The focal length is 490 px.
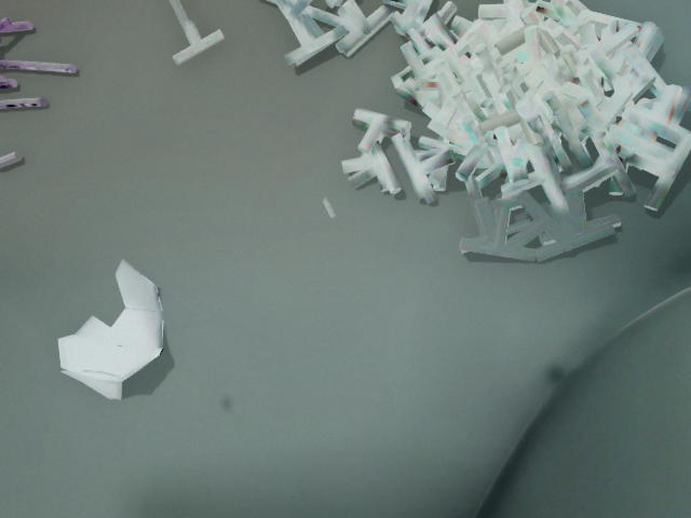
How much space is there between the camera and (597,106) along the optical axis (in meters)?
0.118

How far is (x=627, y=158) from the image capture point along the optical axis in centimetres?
11.6

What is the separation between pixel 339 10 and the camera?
15.0cm

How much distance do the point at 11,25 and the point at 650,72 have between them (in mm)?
222

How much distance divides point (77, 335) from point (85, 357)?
0.43 inches

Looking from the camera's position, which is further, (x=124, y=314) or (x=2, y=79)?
(x=2, y=79)

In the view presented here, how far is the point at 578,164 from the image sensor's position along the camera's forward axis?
122 millimetres

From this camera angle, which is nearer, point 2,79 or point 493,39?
point 493,39

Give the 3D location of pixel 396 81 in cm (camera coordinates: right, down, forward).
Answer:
(1.5, -5.1, 14.0)

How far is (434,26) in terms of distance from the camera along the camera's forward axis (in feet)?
0.448

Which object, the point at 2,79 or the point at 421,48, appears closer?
the point at 421,48

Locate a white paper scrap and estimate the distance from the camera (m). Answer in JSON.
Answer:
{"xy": [87, 346], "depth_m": 0.150}

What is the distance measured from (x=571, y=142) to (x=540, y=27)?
1.19 inches

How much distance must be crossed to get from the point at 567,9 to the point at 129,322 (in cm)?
15.1

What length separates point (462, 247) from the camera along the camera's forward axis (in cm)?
12.3

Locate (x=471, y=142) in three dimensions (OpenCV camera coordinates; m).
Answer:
(0.033, -0.031, 0.128)

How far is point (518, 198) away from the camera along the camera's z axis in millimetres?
118

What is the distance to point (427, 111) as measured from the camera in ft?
0.415
